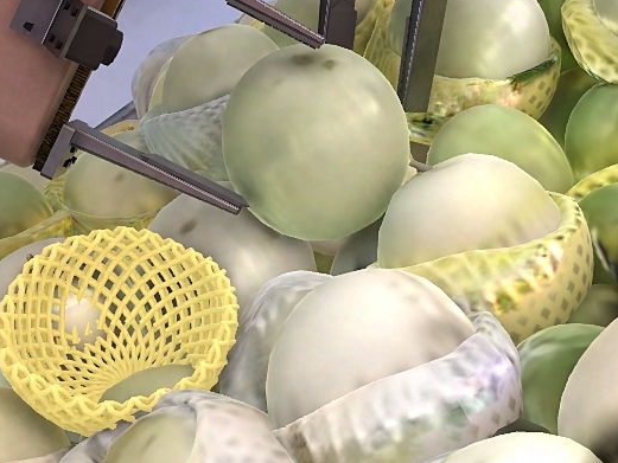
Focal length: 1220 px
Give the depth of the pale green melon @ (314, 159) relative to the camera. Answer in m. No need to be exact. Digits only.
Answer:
0.59
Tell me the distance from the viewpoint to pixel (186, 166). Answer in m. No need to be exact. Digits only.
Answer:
0.71
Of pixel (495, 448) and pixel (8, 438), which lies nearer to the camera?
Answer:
pixel (495, 448)
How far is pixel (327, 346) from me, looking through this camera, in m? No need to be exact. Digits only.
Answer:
0.50
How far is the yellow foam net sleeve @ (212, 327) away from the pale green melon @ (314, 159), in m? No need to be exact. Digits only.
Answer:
0.10
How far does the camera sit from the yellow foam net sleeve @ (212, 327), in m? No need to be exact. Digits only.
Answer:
0.61
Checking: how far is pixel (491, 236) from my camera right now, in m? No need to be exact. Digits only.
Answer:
0.56
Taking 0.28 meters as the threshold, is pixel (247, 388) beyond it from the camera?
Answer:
Yep.
